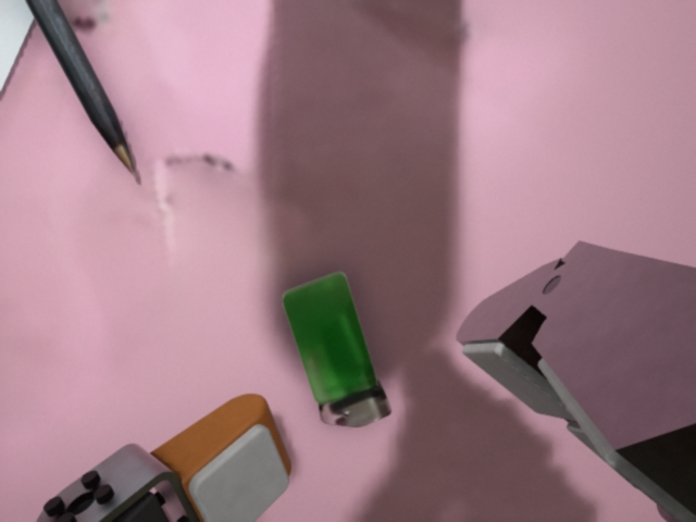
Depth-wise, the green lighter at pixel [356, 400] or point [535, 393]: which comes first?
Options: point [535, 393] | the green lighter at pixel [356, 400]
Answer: point [535, 393]
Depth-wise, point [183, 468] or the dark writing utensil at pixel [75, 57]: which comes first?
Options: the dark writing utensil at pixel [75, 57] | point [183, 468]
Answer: point [183, 468]
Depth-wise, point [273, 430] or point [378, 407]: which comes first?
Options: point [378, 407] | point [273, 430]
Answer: point [273, 430]
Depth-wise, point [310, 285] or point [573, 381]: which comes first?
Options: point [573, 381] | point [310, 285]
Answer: point [573, 381]
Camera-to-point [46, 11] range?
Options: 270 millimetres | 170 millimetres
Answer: 170 millimetres
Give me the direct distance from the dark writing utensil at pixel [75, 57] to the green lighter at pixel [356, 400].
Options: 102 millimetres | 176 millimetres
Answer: 176 millimetres
